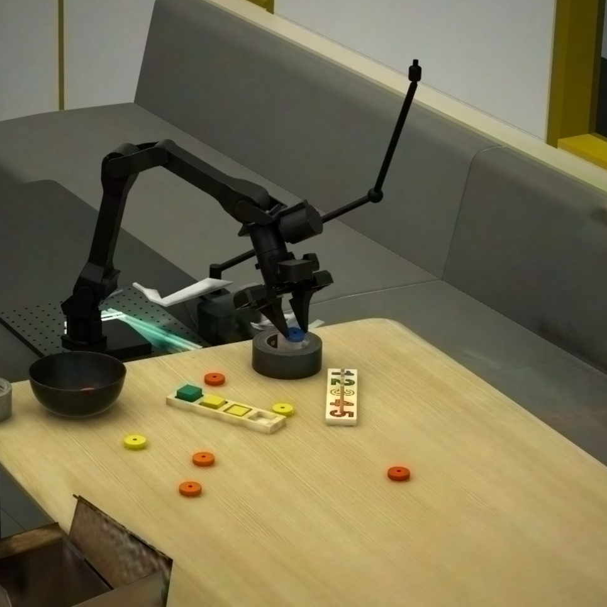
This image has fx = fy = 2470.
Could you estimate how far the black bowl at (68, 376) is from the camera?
Around 4.35 m

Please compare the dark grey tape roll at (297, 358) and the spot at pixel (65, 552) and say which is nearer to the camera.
The spot at pixel (65, 552)

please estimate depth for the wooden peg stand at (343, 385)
Around 4.24 m

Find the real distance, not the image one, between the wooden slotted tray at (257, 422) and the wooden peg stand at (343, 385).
Around 0.16 m

